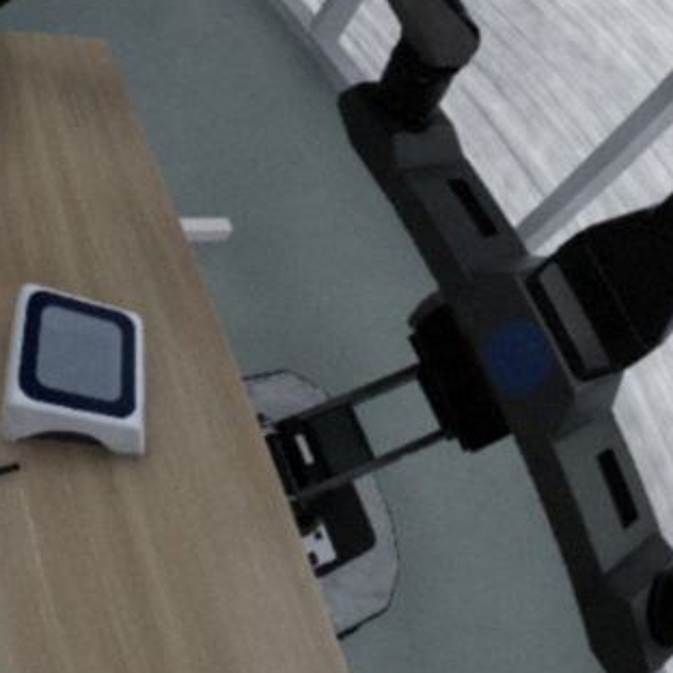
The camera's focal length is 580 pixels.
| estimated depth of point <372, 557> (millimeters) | 1069 |
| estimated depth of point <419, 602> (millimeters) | 1356 |
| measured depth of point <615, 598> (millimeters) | 525 |
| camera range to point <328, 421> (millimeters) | 990 |
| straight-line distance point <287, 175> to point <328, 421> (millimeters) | 1198 |
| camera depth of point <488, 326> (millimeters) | 642 |
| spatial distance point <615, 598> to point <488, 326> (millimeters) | 327 |
